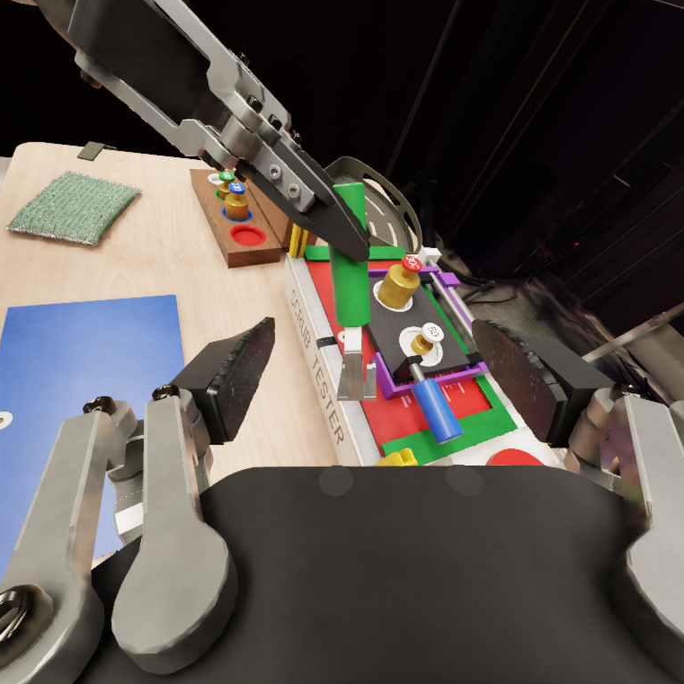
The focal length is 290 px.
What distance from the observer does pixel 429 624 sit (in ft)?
0.10

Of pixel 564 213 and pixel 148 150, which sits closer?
pixel 148 150

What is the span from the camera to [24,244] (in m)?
0.32

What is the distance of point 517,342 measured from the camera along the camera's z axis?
0.09 meters

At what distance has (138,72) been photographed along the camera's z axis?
0.320ft

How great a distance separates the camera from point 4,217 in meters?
0.33

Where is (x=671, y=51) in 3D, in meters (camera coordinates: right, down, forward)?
(0.995, -0.876, 0.856)

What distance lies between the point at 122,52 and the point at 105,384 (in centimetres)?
25.4

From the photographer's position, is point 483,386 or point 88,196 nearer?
point 483,386

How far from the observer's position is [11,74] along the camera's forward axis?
2.728 ft

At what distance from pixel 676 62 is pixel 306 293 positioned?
4.836ft

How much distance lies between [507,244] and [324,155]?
3.138ft

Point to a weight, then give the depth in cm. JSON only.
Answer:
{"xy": [240, 202], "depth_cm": 38.9}

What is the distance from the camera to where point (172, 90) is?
10.4 cm

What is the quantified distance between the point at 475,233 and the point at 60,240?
1.63 m

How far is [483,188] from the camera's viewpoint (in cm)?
122.0

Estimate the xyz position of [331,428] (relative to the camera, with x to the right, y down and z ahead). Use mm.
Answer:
(-10, 84, 282)

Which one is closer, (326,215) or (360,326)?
(326,215)
